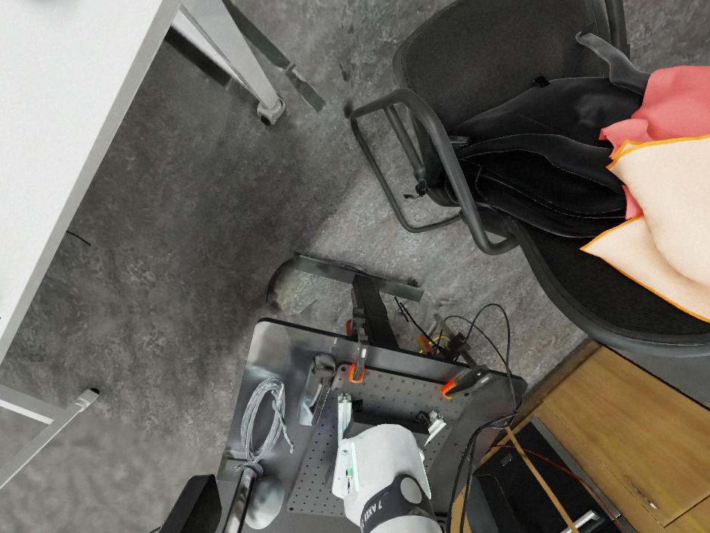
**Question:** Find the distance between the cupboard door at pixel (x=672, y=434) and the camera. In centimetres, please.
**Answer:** 108.8 cm

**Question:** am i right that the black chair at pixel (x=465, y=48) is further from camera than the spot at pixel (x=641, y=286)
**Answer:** yep

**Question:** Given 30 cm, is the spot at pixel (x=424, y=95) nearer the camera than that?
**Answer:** nope

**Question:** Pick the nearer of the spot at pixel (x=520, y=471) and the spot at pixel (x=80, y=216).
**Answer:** the spot at pixel (x=80, y=216)

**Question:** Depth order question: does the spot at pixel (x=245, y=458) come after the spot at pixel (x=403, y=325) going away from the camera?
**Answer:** nope

